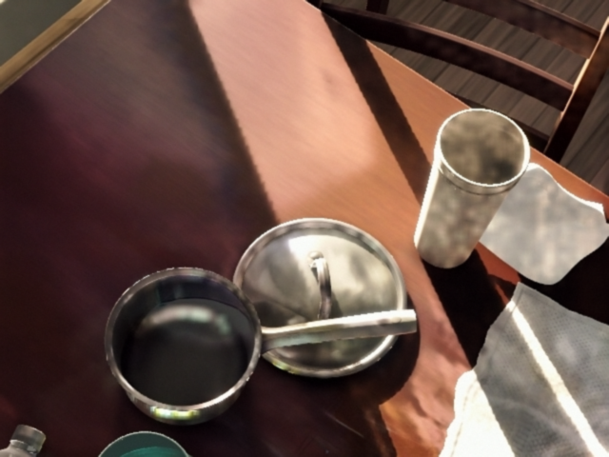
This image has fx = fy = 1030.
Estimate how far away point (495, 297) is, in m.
1.157
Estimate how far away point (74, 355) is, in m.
1.080
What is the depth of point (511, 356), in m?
1.121
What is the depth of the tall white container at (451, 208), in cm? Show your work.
Real span ~ 8.0 cm
Edges: (432, 166), (497, 209)
Span in pixels = sqrt((497 - 432)**2 + (209 - 166)**2) = 78 px
Depth = focal length * real span / span in pixels = 1030 * 8.0 / 78 = 105.6 cm
